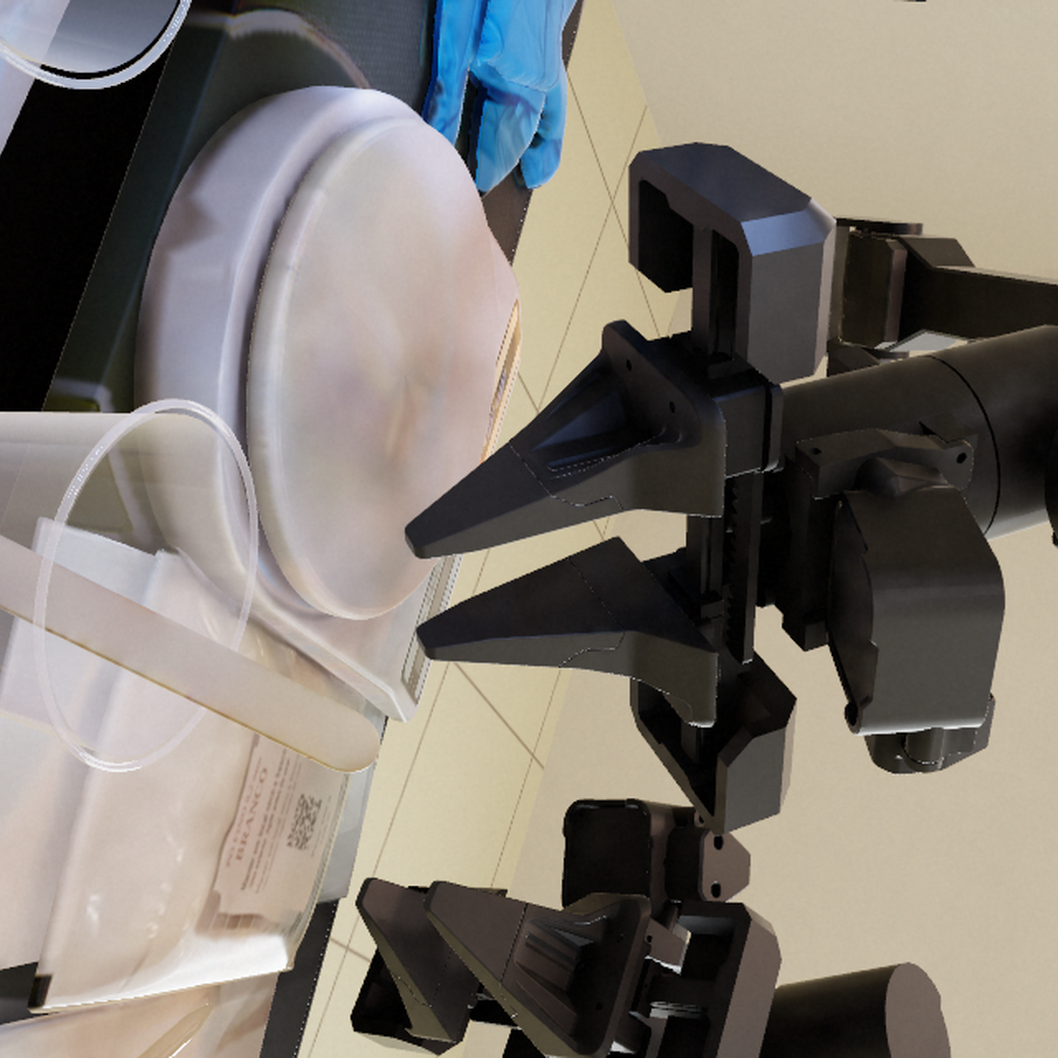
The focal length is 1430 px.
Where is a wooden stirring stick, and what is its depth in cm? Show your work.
Position in the image: (182, 671)
Opposite edges: (195, 702), (223, 645)
Size in pixels = √((223 − 195)² + (702 − 645)²) = 64 px
Real size ≈ 1.4 cm
Distance from the camera = focal length × real size / size in pixels = 1430 × 1.4 / 64 = 31.3 cm
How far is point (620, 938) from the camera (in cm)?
50.4
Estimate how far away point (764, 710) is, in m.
0.402
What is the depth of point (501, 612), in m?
0.371
